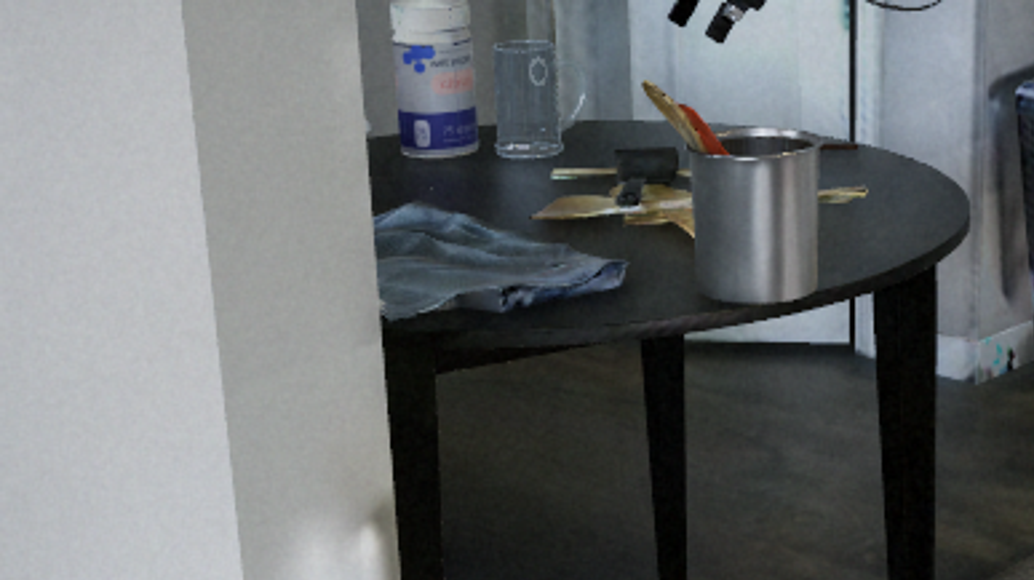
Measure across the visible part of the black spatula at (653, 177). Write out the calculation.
True size ≈ 8.1 cm
Opposite edges: (614, 177), (675, 177)
Size in pixels = 675 − 614 = 61 px
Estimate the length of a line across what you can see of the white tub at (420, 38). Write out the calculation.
True size ≈ 10.9 cm
Opposite edges: (395, 80), (475, 75)
Size in pixels = √((475 − 395)² + (80 − 75)²) = 80 px
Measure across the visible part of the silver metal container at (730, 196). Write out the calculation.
True size ≈ 13.0 cm
Opposite edges: (692, 216), (816, 216)
Size in pixels = 816 − 692 = 124 px
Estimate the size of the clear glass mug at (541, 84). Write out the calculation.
True size ≈ 16.8 cm
Opposite edges: (541, 40), (541, 157)
Size in pixels = 157 − 40 = 117 px
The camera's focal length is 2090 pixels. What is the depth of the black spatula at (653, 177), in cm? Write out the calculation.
Depth = focal length × true size / size in pixels = 2090 × 8.1 / 61 = 277.5 cm
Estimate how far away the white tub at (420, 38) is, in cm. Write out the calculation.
Depth = focal length × true size / size in pixels = 2090 × 10.9 / 80 = 284.8 cm
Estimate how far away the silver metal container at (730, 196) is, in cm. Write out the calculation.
Depth = focal length × true size / size in pixels = 2090 × 13.0 / 124 = 219.1 cm
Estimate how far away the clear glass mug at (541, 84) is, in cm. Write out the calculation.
Depth = focal length × true size / size in pixels = 2090 × 16.8 / 117 = 300.1 cm
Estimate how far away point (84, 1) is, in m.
1.33
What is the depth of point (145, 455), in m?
1.43
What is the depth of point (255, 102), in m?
1.44
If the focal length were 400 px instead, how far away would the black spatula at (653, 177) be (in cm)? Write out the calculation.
Depth = focal length × true size / size in pixels = 400 × 8.1 / 61 = 53.1 cm
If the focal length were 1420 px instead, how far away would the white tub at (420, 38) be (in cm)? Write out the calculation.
Depth = focal length × true size / size in pixels = 1420 × 10.9 / 80 = 193.5 cm
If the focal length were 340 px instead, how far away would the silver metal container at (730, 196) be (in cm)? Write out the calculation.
Depth = focal length × true size / size in pixels = 340 × 13.0 / 124 = 35.6 cm
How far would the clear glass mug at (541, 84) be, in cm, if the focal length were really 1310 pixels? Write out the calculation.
Depth = focal length × true size / size in pixels = 1310 × 16.8 / 117 = 188.1 cm
